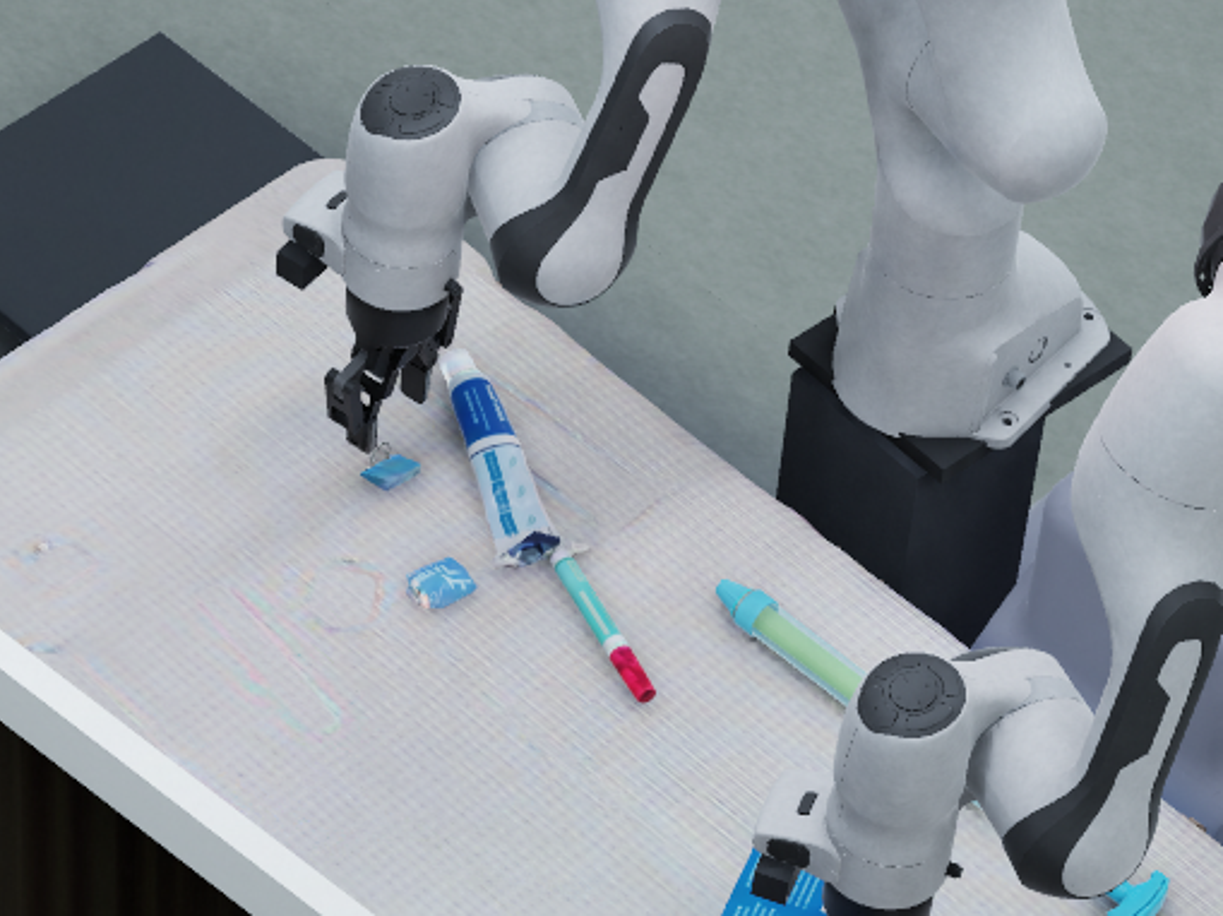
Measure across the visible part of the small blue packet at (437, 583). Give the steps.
Physical span ≈ 5.0 cm
Edges: (409, 598), (467, 569)
Span in pixels = sqrt((467 - 409)^2 + (598 - 569)^2) = 65 px
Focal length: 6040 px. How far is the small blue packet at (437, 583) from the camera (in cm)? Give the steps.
Depth = focal length * physical span / span in pixels = 6040 * 5.0 / 65 = 464.6 cm
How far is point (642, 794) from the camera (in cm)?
434.0
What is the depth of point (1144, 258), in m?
5.733
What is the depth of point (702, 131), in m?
5.823
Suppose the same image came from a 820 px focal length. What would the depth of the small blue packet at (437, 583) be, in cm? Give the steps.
Depth = focal length * physical span / span in pixels = 820 * 5.0 / 65 = 63.1 cm
